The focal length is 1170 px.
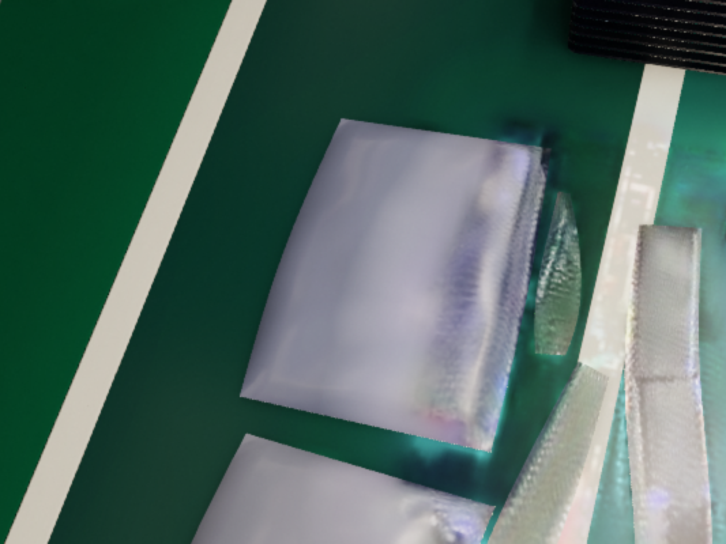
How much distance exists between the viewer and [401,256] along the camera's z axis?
4.010ft

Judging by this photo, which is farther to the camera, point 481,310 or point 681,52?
point 681,52

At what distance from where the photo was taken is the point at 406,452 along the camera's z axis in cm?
115.5

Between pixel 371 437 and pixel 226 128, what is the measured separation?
41.3cm

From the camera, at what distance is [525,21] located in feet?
4.507

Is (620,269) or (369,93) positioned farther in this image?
(369,93)

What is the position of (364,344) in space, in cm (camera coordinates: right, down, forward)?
(0.1, 7.4, 118.2)

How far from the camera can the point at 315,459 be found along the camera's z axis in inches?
45.29

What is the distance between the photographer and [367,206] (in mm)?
1247

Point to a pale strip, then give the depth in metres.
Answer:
(548, 472), 1.126 metres

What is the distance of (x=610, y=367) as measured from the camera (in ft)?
3.837

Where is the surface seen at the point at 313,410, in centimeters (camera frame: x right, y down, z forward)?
(-5.0, 14.0, 118.0)

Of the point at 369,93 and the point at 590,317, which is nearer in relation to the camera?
the point at 590,317

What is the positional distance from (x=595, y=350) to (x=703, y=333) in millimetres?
109

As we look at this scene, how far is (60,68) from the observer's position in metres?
1.406

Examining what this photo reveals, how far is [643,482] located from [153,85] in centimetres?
71.9

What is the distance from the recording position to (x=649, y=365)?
45.76 inches

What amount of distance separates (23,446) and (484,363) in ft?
1.566
